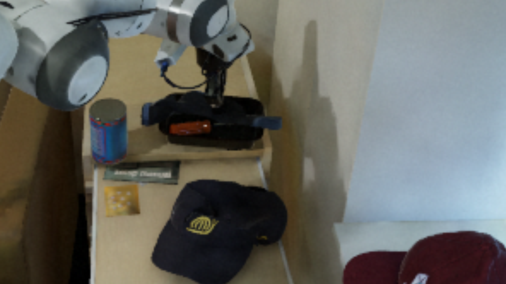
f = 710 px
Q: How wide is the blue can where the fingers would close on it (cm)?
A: 7
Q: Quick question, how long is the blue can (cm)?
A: 13
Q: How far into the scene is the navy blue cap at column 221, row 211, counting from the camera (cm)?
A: 138
